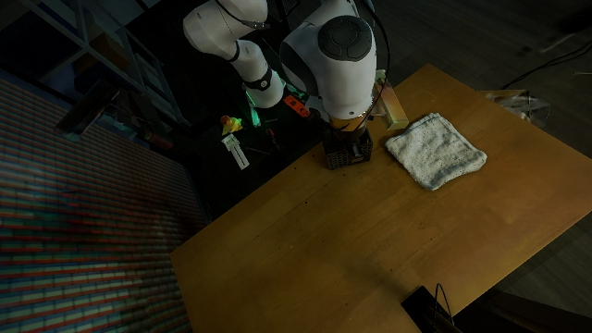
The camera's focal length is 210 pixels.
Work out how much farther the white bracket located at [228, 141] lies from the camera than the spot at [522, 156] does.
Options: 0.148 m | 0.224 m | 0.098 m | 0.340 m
0.340 m
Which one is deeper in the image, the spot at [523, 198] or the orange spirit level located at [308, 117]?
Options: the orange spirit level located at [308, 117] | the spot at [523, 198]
the orange spirit level located at [308, 117]
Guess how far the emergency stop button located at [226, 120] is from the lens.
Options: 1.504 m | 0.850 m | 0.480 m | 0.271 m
0.850 m
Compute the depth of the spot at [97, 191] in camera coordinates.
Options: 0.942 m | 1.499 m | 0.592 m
0.942 m
